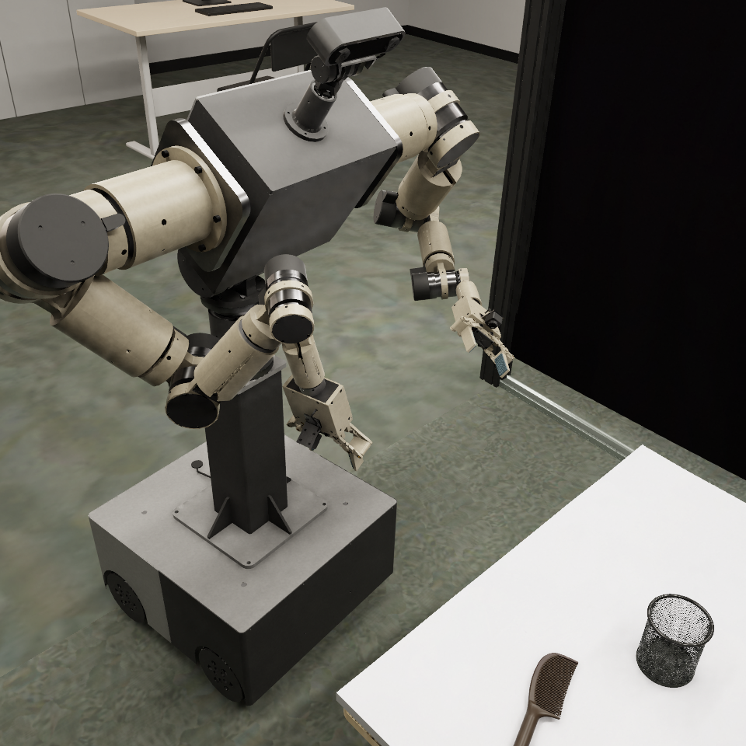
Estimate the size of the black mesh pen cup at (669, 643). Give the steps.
Physical size ≈ 12.9 cm
Endpoints: (652, 681), (690, 599)
Size in pixels = √((690 − 652)² + (681 − 599)²) = 90 px
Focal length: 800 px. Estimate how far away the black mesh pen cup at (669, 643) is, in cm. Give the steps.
Depth = focal length × physical size ÷ size in pixels = 800 × 12.9 ÷ 90 = 114.7 cm
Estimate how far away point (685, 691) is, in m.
1.131
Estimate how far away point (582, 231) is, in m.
2.433
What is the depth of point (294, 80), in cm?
125.8
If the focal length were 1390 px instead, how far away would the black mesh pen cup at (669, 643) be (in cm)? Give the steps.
Depth = focal length × physical size ÷ size in pixels = 1390 × 12.9 ÷ 90 = 199.2 cm
